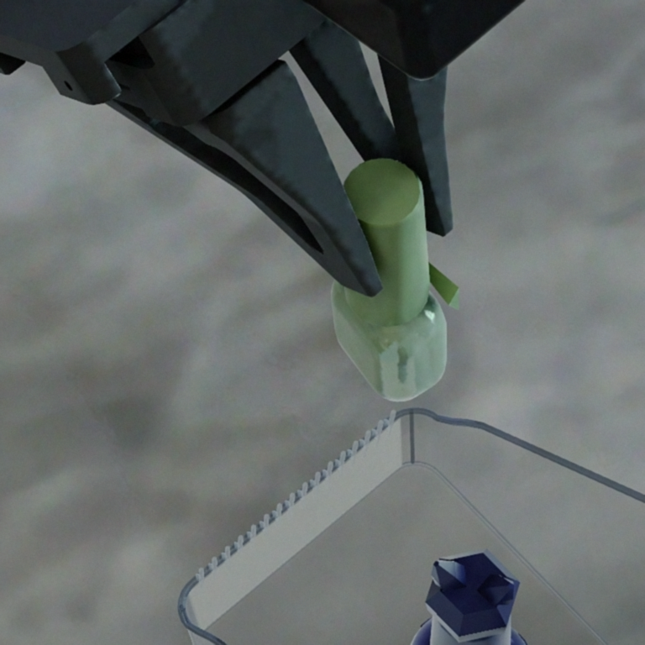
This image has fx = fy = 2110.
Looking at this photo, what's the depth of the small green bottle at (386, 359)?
The depth of the small green bottle at (386, 359) is 51.1cm.
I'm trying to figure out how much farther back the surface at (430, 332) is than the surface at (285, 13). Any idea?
The extra depth of the surface at (430, 332) over the surface at (285, 13) is 8.8cm.
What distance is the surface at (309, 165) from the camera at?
The surface at (309, 165) is at a depth of 44.0cm.
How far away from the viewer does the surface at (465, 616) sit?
The image puts the surface at (465, 616) at a depth of 48.9cm.
